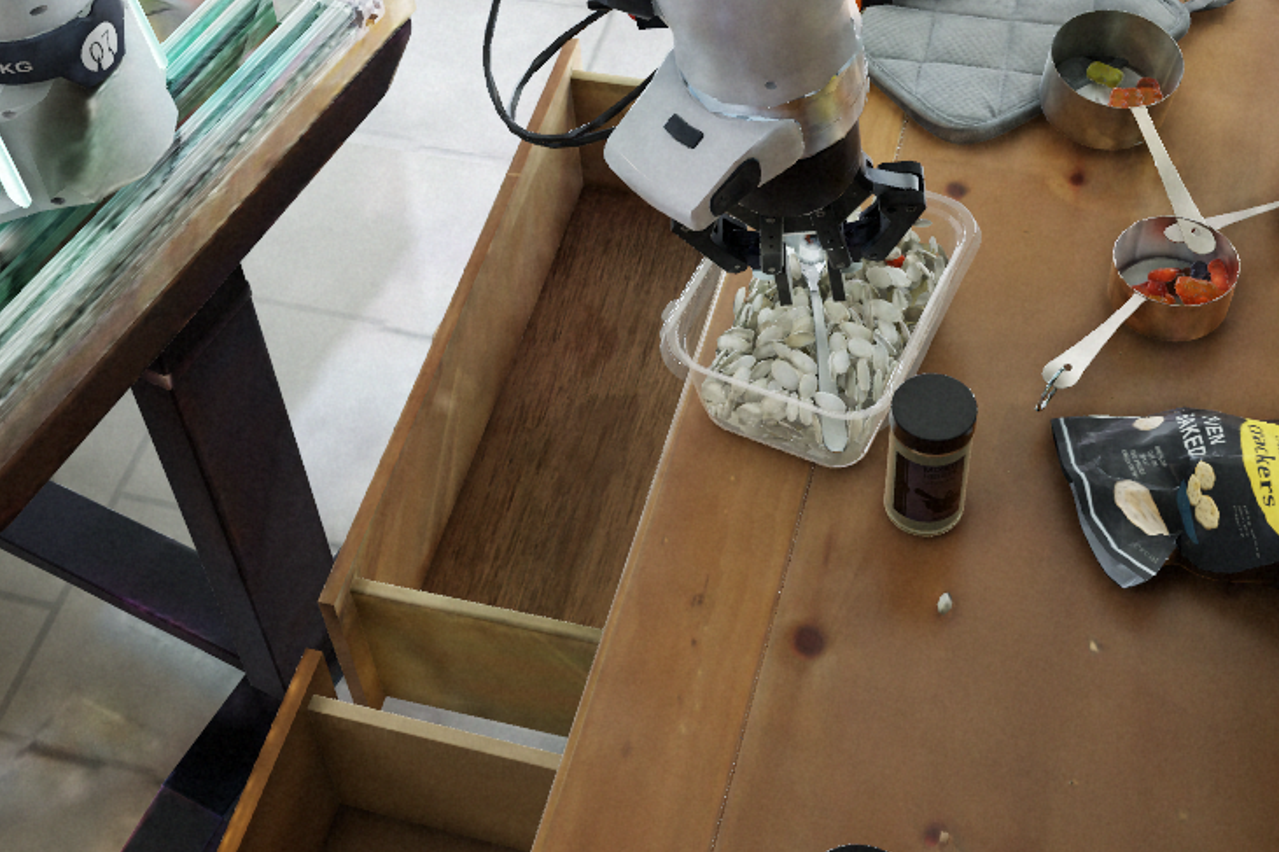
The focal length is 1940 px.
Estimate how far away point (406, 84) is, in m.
2.624
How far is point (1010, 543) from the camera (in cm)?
105.0
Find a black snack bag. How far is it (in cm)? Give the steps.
Position in the image: (1278, 488)
Endpoints: (1223, 580), (1228, 414)
Size in pixels = sqrt((1228 - 1223)**2 + (580 - 414)**2) = 166 px
Real size ~ 9.3 cm
Distance = focal length * real size / size in pixels = 1940 * 9.3 / 166 = 108.7 cm
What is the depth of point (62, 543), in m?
1.990
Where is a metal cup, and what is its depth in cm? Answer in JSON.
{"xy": [1146, 237], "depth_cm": 116.2}
